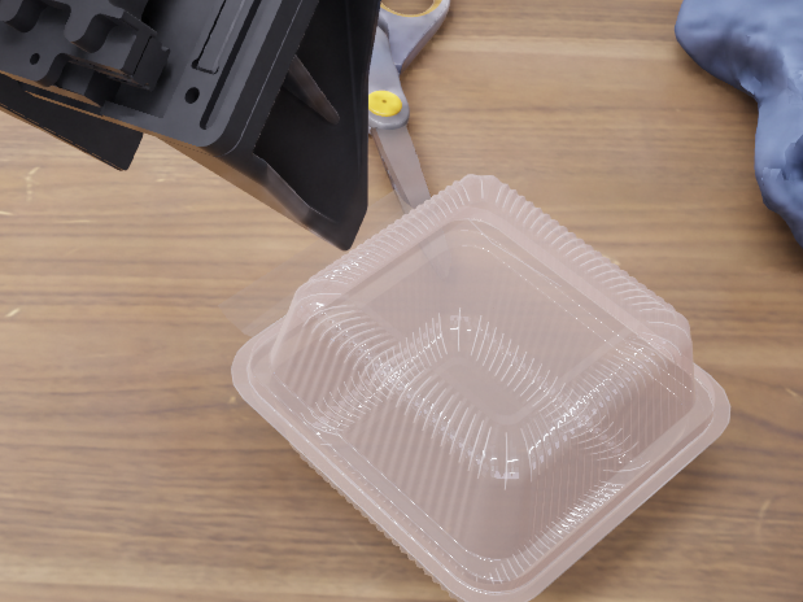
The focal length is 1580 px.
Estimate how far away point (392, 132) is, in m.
0.667
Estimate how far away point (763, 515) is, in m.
0.555
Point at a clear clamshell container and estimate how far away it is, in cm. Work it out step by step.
Location: (498, 315)
Opposite edges: (337, 489), (603, 256)
Span in the image = √((603 − 337)² + (489 − 256)²) = 354 px
True span ≈ 11.5 cm
Distance from the camera = focal length × true span ÷ span in the image = 1580 × 11.5 ÷ 354 = 51.3 cm
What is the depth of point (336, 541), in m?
0.543
